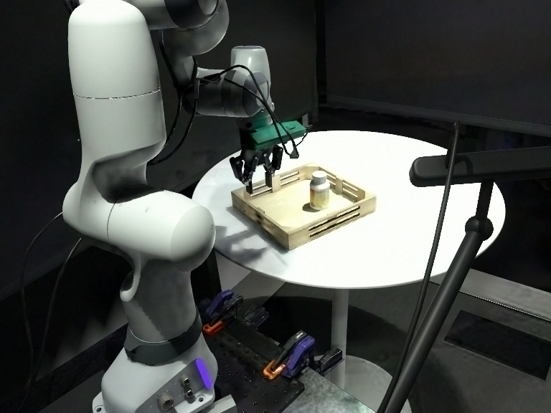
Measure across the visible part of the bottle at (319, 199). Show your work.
True size ≈ 8.6 cm
Endpoints: (319, 180), (319, 210)
Size in pixels = 210 - 180 = 30 px
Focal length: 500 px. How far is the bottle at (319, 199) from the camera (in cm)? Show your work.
Depth = focal length × true size / size in pixels = 500 × 8.6 / 30 = 143.3 cm
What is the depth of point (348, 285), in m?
1.12
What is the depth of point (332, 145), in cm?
176.8
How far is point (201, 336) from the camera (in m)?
0.86
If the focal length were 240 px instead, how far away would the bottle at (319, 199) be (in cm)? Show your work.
Depth = focal length × true size / size in pixels = 240 × 8.6 / 30 = 68.8 cm
